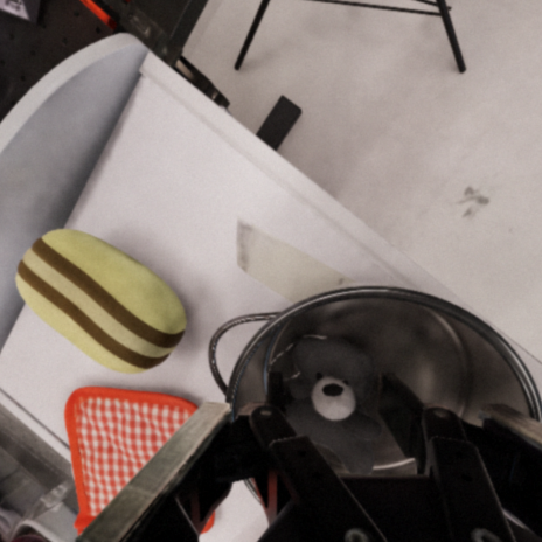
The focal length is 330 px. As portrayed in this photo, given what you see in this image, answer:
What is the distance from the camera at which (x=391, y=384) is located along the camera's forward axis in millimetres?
143

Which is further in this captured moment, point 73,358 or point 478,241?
point 478,241

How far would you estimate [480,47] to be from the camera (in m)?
0.87

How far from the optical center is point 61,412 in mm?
225

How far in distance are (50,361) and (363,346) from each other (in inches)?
8.26

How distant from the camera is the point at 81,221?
20.6 centimetres

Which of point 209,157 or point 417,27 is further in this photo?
point 417,27

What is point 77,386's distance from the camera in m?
0.22

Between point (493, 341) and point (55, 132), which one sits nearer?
point (493, 341)

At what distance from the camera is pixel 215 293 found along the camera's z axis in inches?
7.60

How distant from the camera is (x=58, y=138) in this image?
0.582 feet

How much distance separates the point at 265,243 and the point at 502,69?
99.6cm

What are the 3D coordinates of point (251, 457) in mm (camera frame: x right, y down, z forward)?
(-7, 64, 107)

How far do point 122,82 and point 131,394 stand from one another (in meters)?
0.18

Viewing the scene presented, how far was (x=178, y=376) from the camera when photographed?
0.668 ft

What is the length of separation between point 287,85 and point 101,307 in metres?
0.97

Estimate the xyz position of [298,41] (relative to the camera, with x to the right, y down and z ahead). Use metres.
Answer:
(0.072, -0.596, 0.952)
